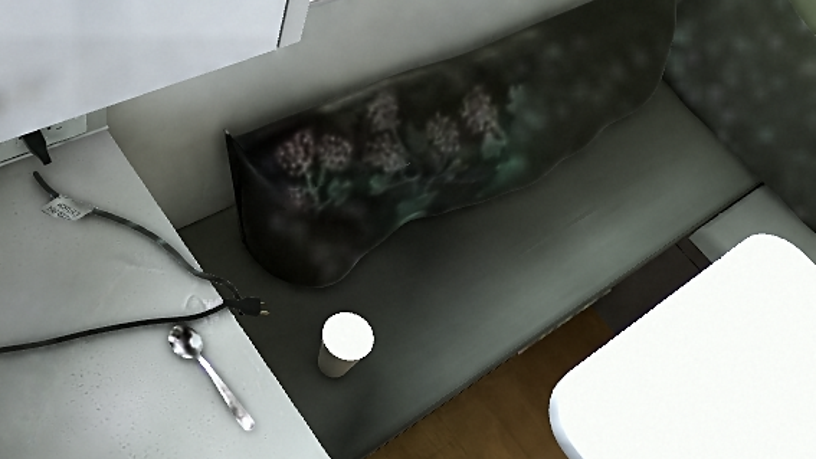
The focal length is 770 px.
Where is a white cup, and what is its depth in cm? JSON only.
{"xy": [341, 330], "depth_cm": 137.7}
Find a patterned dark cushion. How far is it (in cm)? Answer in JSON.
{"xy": [301, 180], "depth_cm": 132.5}
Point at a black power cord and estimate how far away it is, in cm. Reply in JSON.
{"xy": [243, 305], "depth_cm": 99.1}
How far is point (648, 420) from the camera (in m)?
1.27
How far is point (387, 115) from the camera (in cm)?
142.8
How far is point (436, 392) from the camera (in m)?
1.45
